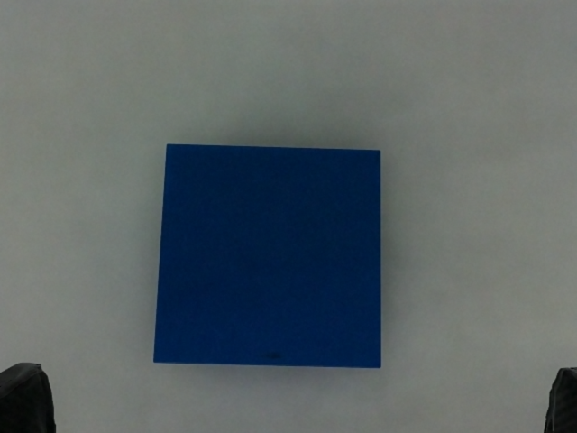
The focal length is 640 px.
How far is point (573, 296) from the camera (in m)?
0.194
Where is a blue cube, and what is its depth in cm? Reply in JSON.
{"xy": [267, 215], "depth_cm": 14.5}
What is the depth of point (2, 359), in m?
0.187
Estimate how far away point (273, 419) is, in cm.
18.5
